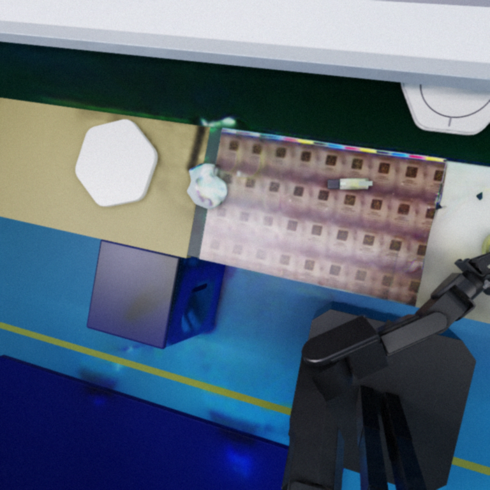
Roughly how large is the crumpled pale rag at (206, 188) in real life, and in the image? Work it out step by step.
Real size ≈ 12.9 cm
Edge pixels: (195, 165), (216, 206)
Size in the image = √((216 − 195)² + (206 − 165)²) = 46 px
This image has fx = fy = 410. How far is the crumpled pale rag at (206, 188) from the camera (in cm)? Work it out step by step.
Depth = focal length × real size ÷ size in the image = 410 × 12.9 ÷ 46 = 115.0 cm
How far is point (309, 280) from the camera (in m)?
1.088
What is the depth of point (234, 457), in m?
1.948
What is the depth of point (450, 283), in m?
0.908
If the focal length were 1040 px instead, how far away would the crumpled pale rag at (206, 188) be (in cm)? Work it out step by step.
Depth = focal length × real size ÷ size in the image = 1040 × 12.9 ÷ 46 = 291.7 cm
